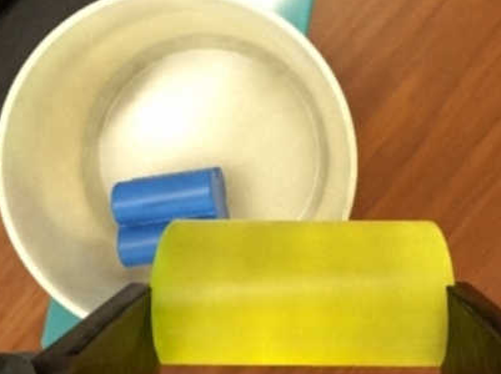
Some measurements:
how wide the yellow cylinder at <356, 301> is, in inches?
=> 1.1 inches
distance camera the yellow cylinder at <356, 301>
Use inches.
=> 3.4 inches
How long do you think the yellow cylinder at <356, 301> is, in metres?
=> 0.055 metres
